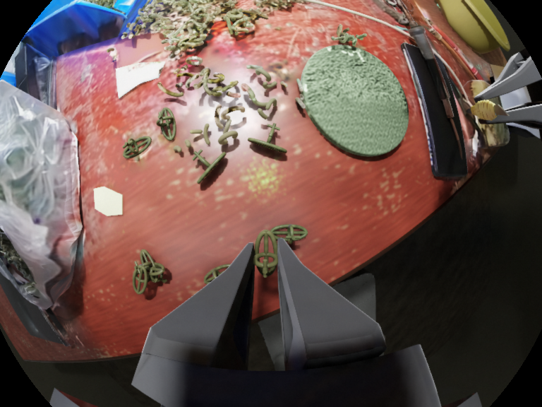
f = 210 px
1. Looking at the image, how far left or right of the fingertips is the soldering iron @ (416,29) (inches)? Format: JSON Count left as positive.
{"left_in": -6.9}
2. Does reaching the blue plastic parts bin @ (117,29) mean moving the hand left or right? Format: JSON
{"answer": "left"}
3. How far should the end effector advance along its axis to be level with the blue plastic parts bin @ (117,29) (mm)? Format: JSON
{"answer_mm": 102}
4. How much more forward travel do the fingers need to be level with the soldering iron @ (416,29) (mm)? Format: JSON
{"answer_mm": 132}
